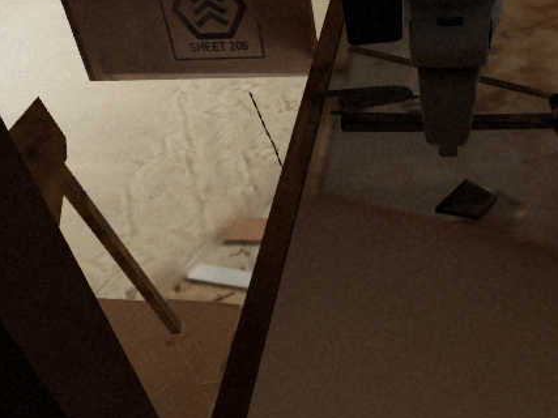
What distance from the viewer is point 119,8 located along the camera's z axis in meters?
1.064

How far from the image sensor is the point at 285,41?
1.046 m

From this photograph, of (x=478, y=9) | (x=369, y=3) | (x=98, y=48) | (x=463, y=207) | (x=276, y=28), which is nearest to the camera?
(x=478, y=9)

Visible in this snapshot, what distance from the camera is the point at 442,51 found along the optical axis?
61.4cm

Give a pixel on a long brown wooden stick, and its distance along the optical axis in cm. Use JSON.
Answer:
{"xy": [528, 90], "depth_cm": 78.6}

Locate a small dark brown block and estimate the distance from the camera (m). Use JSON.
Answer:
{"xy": [461, 201], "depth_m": 0.681}

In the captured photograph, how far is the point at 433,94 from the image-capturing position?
24.99 inches

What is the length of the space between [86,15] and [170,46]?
0.414 feet

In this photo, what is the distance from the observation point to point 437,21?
0.628 m

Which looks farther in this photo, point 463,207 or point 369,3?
point 369,3

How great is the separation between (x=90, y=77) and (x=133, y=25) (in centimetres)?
13.3

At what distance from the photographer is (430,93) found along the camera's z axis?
0.635 m

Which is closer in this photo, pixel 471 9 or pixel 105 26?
pixel 471 9

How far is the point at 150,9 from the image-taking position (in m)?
1.055

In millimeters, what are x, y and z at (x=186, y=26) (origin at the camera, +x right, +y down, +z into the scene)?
(-131, -257, 1063)

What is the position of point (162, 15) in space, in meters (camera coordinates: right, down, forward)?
(-0.163, -0.272, 1.057)

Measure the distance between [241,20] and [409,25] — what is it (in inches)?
17.25

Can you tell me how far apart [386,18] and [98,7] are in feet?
1.416

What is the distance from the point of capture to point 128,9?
1.062m
